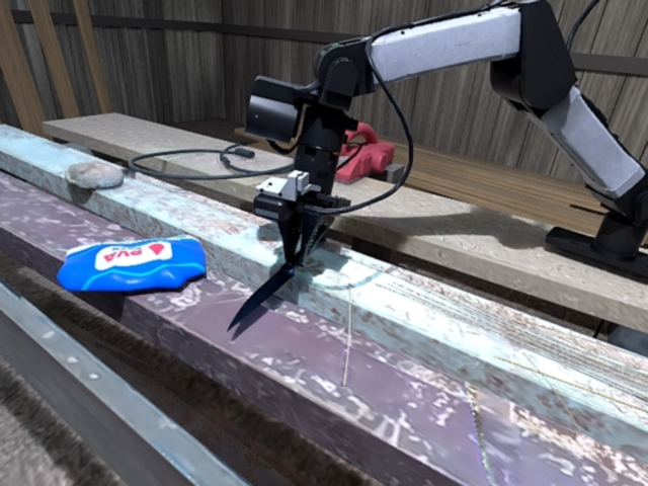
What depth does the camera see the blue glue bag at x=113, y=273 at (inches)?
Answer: 19.9 inches.
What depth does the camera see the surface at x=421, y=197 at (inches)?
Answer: 36.8 inches.
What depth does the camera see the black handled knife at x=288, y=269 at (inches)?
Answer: 21.2 inches.
